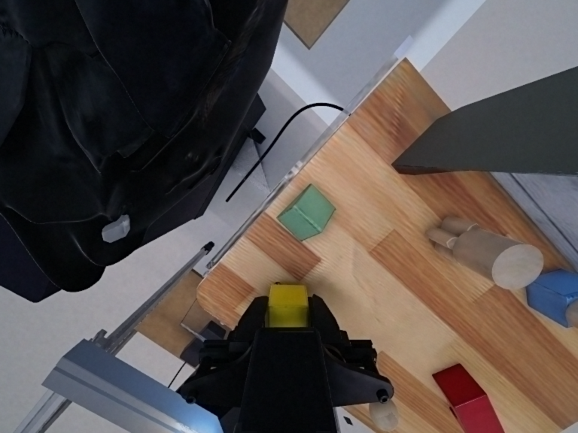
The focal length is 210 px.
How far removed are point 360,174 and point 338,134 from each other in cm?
3.5

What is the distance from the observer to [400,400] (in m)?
0.22

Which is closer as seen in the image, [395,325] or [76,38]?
[76,38]

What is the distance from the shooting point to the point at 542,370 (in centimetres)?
20.6

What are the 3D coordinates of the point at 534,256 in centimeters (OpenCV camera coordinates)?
(13.9, 2.3, 11.8)

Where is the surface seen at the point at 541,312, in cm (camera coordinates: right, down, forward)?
(21.6, 8.2, 17.8)

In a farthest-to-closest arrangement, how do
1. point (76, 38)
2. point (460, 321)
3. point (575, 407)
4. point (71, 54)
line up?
1. point (575, 407)
2. point (460, 321)
3. point (71, 54)
4. point (76, 38)

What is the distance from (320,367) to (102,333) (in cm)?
27.4

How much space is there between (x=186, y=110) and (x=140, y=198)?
0.469ft

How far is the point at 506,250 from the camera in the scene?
0.383ft

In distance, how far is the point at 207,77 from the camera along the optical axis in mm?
152

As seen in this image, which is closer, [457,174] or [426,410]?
[457,174]

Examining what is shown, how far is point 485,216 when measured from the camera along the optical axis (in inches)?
6.70

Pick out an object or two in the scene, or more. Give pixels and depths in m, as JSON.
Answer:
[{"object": "green triangular prism", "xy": [313, 209], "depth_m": 0.156}, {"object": "red arch", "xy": [476, 405], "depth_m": 0.178}, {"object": "blue cube", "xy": [549, 298], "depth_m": 0.168}]

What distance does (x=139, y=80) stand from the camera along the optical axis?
0.13 meters

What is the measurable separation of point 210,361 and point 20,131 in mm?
219

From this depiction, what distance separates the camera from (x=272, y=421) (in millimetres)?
60

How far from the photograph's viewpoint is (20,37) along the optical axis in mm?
134
